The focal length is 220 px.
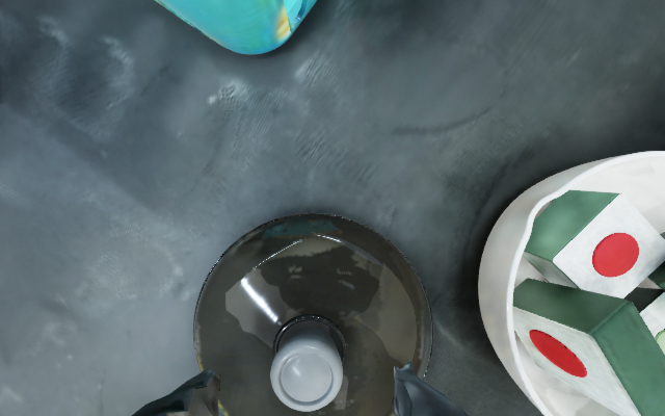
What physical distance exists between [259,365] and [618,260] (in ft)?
0.499

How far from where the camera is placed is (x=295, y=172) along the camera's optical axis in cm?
11.1

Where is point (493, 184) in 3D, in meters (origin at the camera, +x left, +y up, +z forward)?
(-0.081, 0.012, 0.111)

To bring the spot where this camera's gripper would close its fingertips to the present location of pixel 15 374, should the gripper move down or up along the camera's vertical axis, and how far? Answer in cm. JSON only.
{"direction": "down", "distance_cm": 2.8}

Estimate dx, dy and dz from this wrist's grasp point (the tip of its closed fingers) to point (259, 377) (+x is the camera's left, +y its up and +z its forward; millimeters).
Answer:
(24, -14, 19)

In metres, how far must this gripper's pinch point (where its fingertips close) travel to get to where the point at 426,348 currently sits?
0.057

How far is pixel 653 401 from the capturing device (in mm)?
70

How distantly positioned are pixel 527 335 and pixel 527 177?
7.4 centimetres

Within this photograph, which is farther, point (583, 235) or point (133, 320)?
point (133, 320)

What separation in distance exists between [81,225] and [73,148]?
3.9 centimetres

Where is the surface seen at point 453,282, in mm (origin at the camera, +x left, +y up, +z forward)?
(-62, -38, 113)

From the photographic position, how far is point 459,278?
0.113 metres

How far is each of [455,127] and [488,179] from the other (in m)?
0.031

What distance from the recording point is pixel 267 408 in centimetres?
9.8

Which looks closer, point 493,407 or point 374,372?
point 374,372

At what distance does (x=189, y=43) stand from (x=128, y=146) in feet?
0.195

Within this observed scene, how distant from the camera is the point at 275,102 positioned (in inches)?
4.31

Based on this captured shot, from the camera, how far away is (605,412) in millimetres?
96

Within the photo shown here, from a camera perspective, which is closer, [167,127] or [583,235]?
[583,235]

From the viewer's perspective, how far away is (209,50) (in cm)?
10.8

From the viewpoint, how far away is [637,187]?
0.333 feet

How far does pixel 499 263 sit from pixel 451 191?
0.130ft

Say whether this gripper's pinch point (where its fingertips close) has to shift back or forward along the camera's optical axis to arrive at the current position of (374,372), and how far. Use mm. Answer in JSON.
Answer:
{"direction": "forward", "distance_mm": 18}

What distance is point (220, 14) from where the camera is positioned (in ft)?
0.225

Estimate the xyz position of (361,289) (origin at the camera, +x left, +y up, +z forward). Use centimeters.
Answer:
(-1.2, -3.5, 9.5)
